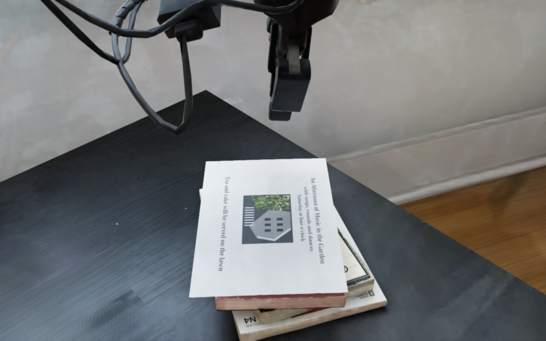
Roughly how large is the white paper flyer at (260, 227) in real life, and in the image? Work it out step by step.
True size ≈ 12.8 cm
Edge pixels: (197, 229), (336, 225)
Apparent size = √((336 - 197)² + (229 - 225)²) = 139 px
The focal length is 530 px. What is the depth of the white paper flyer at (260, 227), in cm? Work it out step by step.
Distance from the camera = focal length × true size / apparent size = 530 × 12.8 / 139 = 48.8 cm
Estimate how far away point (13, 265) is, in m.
0.52
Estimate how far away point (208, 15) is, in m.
0.34
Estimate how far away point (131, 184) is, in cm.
60.8
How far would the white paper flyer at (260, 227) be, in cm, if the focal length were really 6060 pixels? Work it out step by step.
Distance from the camera = focal length × true size / apparent size = 6060 × 12.8 / 139 = 558.0 cm
